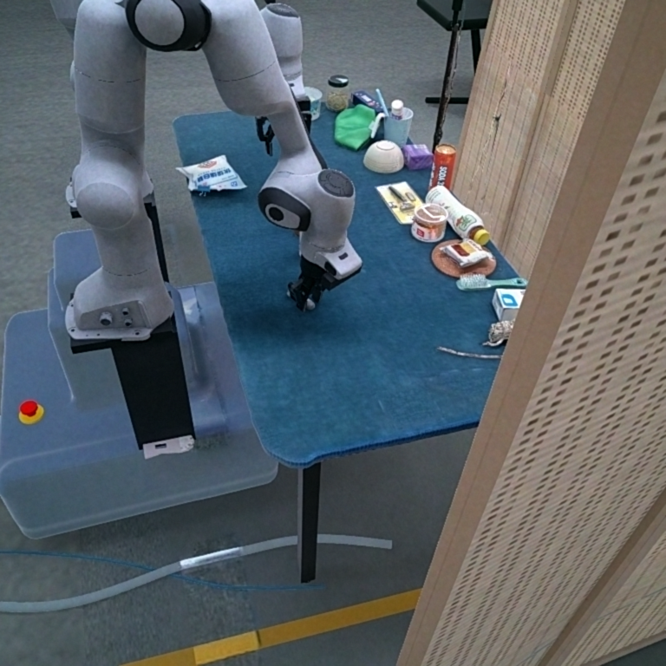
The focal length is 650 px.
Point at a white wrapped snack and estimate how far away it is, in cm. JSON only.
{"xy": [475, 253], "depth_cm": 156.9}
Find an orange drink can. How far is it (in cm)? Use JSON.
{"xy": [446, 175], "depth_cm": 174.1}
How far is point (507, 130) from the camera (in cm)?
257.4
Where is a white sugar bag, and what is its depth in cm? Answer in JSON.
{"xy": [222, 171], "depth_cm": 178.2}
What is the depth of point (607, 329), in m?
0.544
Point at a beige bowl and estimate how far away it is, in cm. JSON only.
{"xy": [381, 162], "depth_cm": 187.8}
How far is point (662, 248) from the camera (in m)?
0.501
